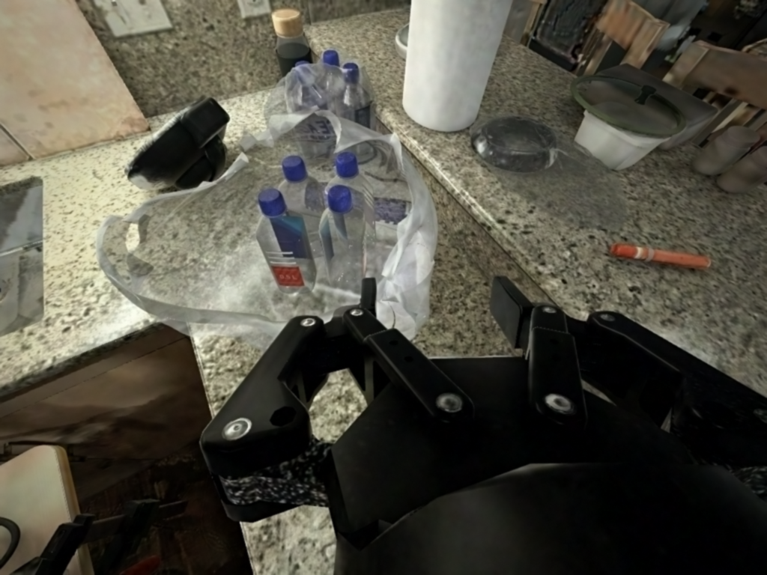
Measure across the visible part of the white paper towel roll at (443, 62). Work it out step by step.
True span ~ 14.6 cm
Endpoints: (406, 59), (492, 67)
Span in pixels = sqrt((492 - 406)**2 + (67 - 59)**2) = 86 px
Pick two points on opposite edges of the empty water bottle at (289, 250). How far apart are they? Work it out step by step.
True span ~ 6.9 cm
Endpoints: (264, 257), (310, 246)
Span in pixels = sqrt((310 - 264)**2 + (257 - 246)**2) = 47 px
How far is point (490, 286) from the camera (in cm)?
51.9
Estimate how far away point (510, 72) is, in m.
0.68
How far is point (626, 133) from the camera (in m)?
0.46
